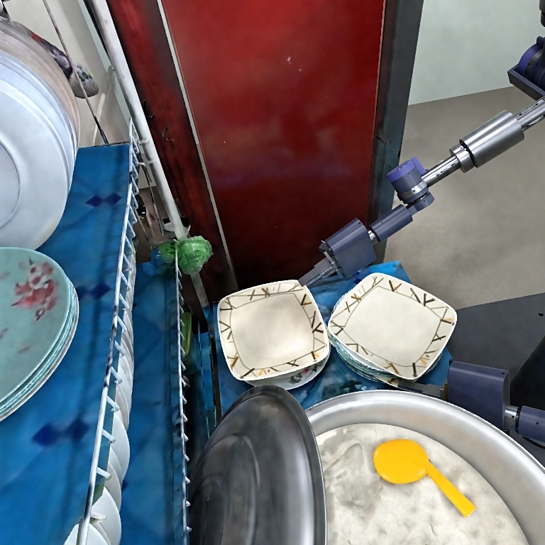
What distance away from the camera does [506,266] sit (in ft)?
5.414

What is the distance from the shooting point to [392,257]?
1.751m

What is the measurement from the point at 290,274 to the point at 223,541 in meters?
0.902

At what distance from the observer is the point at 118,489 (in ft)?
1.641

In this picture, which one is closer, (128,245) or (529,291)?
(128,245)

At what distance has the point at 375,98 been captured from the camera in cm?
93.6

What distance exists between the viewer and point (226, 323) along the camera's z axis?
0.857 meters

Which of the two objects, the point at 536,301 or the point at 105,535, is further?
the point at 536,301

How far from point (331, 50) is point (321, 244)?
414 mm

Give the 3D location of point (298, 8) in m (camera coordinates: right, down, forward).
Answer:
(0.051, -0.518, 0.775)

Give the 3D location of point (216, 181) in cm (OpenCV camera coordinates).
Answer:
(-14.5, -23.7, 102.7)

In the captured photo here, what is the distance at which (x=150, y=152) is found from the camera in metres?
0.674

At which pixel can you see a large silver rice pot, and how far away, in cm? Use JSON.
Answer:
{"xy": [477, 437], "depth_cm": 55.6}

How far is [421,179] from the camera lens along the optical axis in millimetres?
848

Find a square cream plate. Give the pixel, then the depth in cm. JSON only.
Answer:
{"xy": [267, 340], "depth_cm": 84.4}

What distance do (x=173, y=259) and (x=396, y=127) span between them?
0.647m

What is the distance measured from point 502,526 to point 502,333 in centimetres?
56.4

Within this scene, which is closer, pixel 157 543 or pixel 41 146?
pixel 41 146

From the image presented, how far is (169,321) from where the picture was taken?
74.7 centimetres
